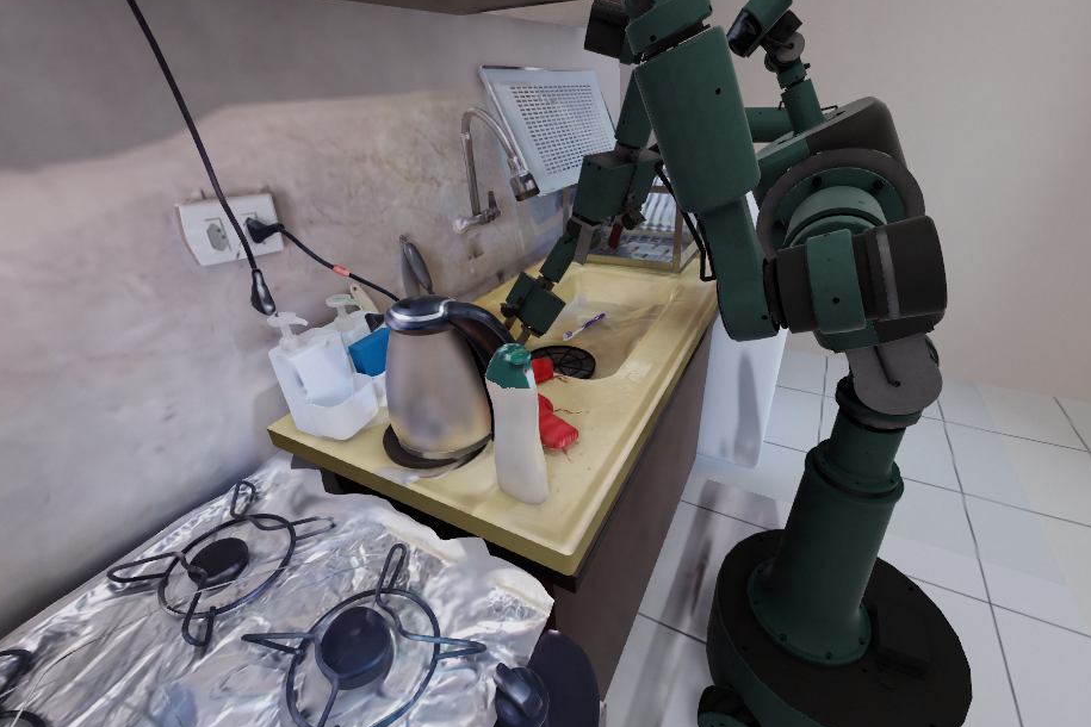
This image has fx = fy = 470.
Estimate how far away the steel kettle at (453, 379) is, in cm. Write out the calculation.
True span ~ 21.7 cm
Opposite edges: (432, 294), (471, 451)
Span in the image = sqrt((471 - 432)**2 + (451 - 294)**2) = 162 px
Distance = focal length * true span / span in the image = 470 * 21.7 / 162 = 63.0 cm
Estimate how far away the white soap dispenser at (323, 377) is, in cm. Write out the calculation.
True span ~ 18.4 cm
Opposite edges: (300, 318), (348, 438)
Span in the image = sqrt((348 - 300)**2 + (438 - 318)**2) = 129 px
Distance = focal length * true span / span in the image = 470 * 18.4 / 129 = 67.0 cm
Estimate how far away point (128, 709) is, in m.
0.446
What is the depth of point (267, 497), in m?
0.667
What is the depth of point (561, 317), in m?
1.285
